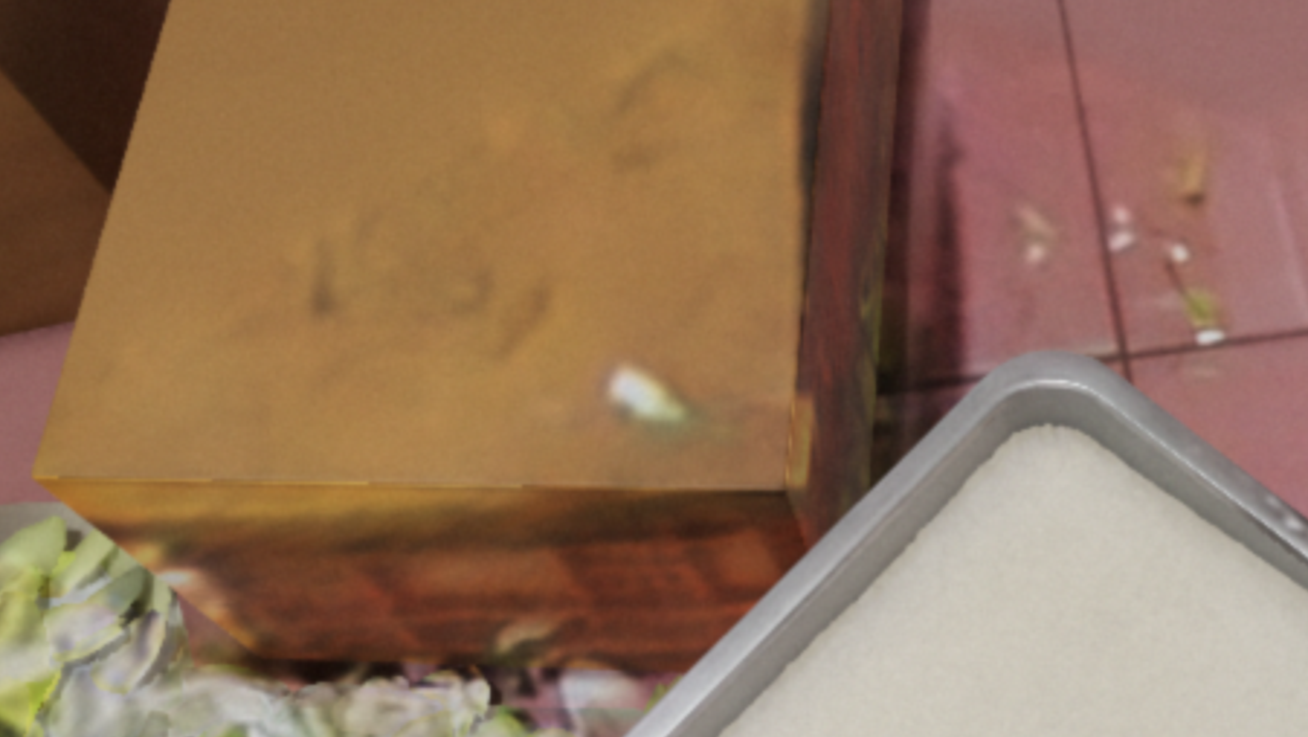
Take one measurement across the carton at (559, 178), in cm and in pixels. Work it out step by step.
True span ≈ 38.4 cm
Edges: (127, 148), (887, 201)
Span in pixels = √((887 − 127)² + (201 − 148)²) = 762 px
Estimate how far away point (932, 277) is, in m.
1.066
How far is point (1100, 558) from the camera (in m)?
0.658
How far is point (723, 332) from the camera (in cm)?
77.7
